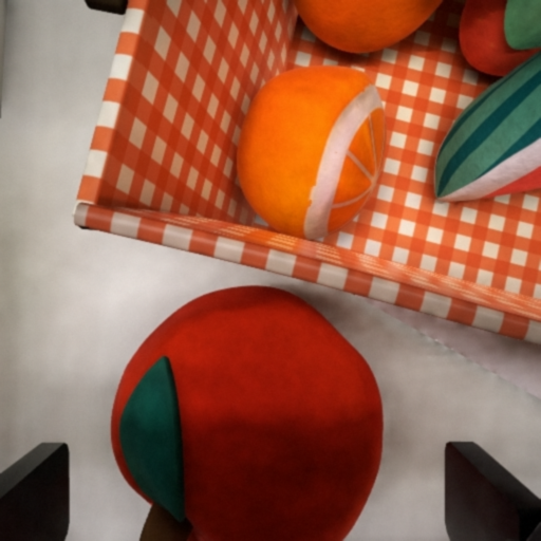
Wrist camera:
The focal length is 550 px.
From where this photo was taken, how far away is the red apple plush toy located at (203, 424)?
0.130 metres
From where this photo was taken, how far away is the orange fruit plush toy located at (282, 160)?
0.153 metres
What distance is there between pixel (36, 466) and the orange fruit plush toy located at (282, 160)?
0.096 metres
What is the Euclidean distance between the red apple plush toy located at (203, 424) and pixel (420, 379)?
0.104 metres
Please compute the straight-line distance between pixel (202, 515) and pixel (450, 137).
0.145 metres
Identify whichever of pixel (202, 515) and pixel (36, 466) lies farther from the camera.
pixel (202, 515)
Quick sanity check: pixel (79, 153) more than 0.1 metres out from the camera? (Y/N)
Y
